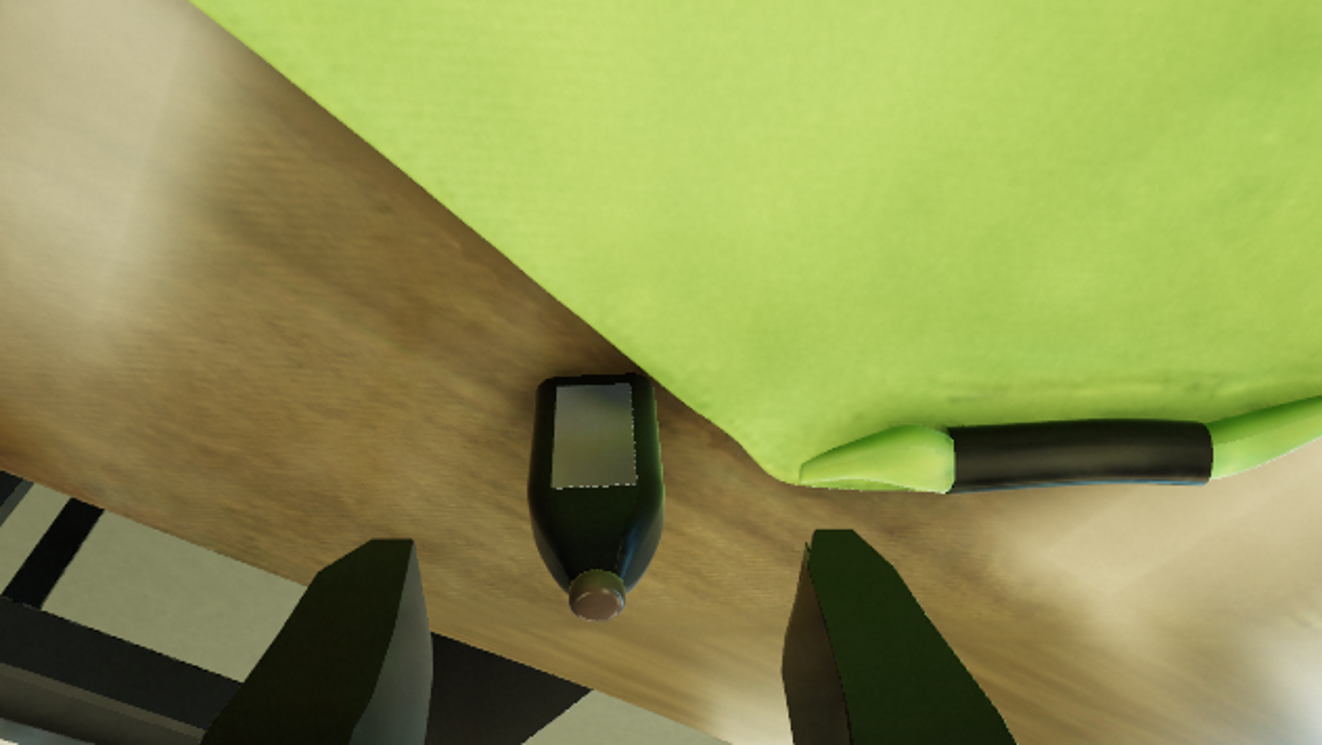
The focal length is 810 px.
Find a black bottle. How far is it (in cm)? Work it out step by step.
Position in the image: (578, 530)
Edges: (527, 483), (663, 483)
Apparent size = 663 - 527 = 136 px
Real size ~ 2.1 cm
Distance = focal length * real size / apparent size = 810 * 2.1 / 136 = 12.5 cm
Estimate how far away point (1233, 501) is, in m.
0.171
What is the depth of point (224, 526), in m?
0.170
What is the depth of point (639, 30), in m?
0.109
